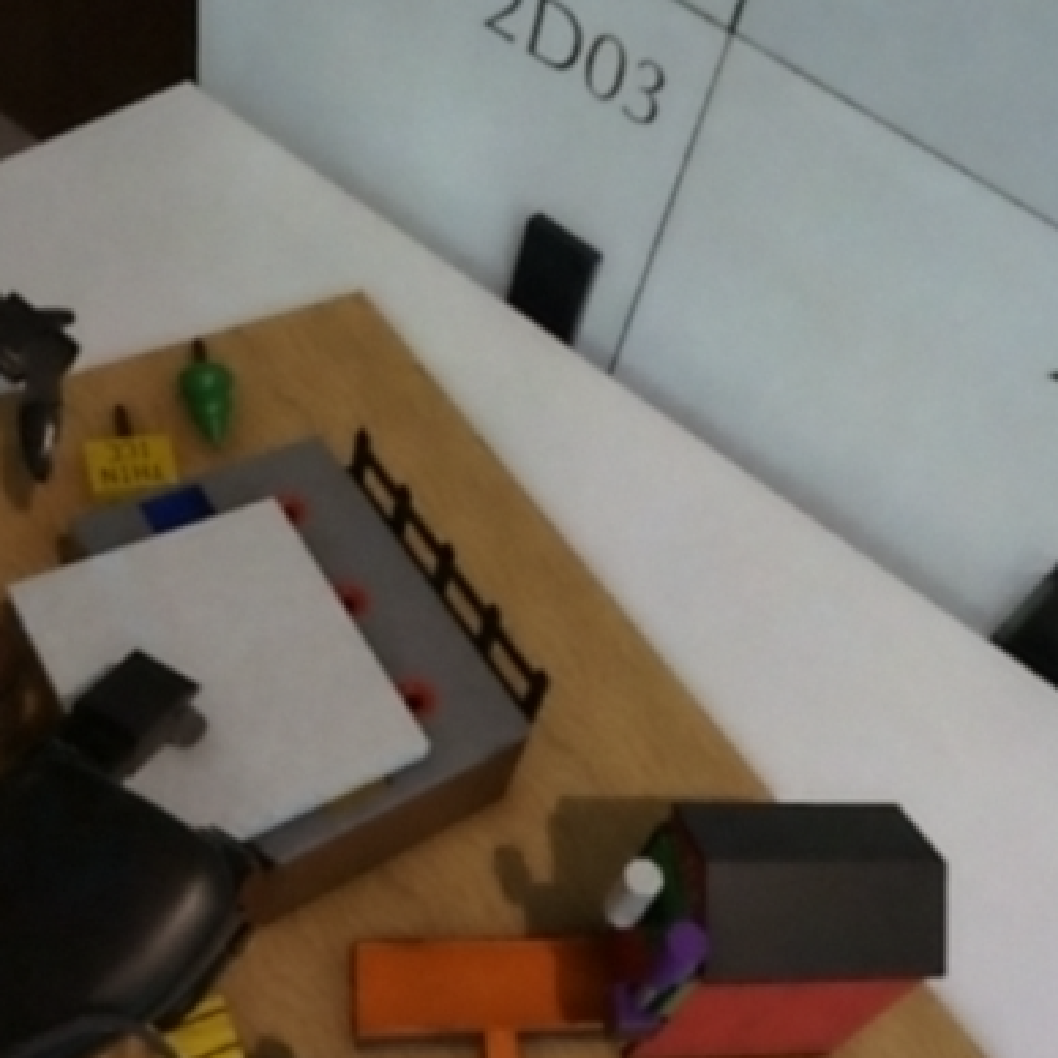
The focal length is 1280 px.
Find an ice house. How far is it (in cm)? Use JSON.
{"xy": [824, 871], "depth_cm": 46.0}
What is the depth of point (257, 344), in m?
0.734
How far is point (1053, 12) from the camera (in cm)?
55.6
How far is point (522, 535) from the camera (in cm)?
69.2
